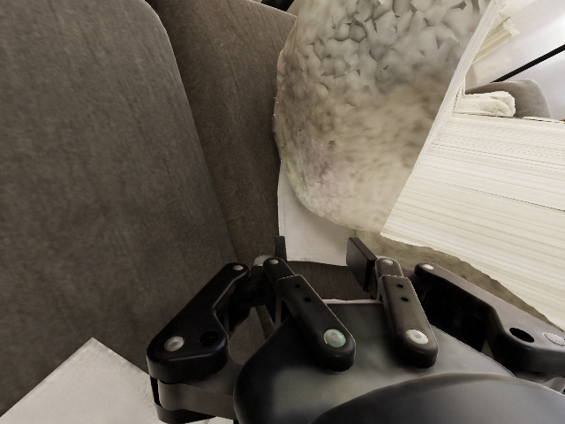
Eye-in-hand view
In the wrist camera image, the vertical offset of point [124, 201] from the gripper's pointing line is 0.034 m up.
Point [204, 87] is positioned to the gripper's left.
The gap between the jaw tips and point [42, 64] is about 0.214 m.
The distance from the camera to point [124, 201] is 0.169 m.
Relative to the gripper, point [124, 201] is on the left.
